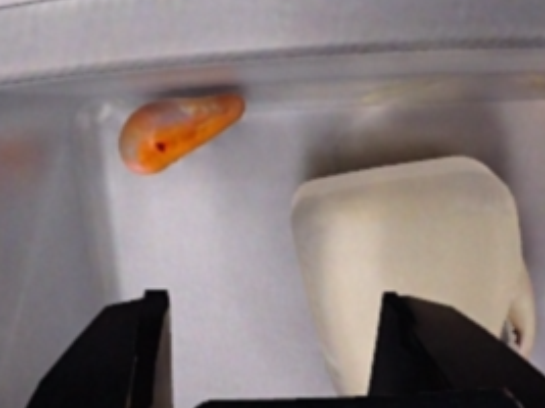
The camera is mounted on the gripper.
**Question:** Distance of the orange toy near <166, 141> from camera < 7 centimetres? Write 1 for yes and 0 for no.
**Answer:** 0

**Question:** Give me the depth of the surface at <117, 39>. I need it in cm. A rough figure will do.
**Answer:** Close to 12 centimetres.

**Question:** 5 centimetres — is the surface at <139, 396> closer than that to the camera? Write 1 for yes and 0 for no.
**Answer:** 0

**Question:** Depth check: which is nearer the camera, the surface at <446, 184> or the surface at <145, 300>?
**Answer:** It looks like the surface at <145, 300> is nearer.

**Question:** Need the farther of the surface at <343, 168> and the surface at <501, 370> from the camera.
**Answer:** I think the surface at <343, 168>.

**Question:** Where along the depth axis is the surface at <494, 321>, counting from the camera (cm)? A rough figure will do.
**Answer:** The surface at <494, 321> sits about 16 centimetres away.

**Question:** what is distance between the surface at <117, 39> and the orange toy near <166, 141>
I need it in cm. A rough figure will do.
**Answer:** They're about 6 centimetres apart.

